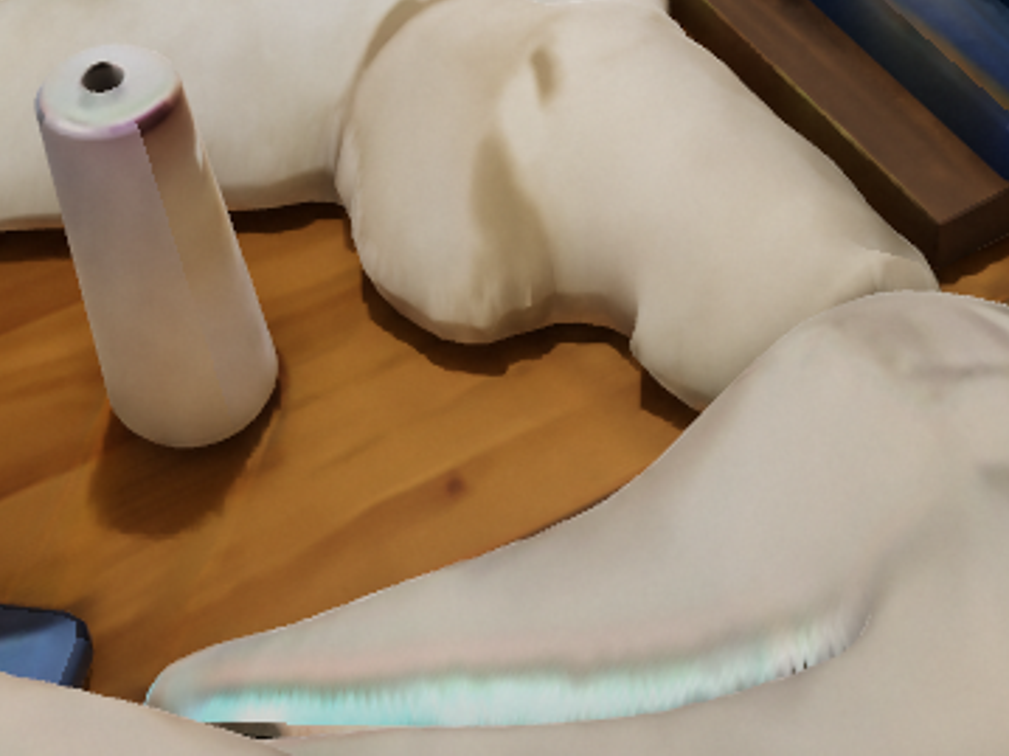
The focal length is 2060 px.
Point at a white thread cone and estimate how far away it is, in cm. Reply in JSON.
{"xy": [172, 229], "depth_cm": 52.6}
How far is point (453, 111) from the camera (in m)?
0.62
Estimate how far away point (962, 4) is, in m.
0.64
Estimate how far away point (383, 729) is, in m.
0.49
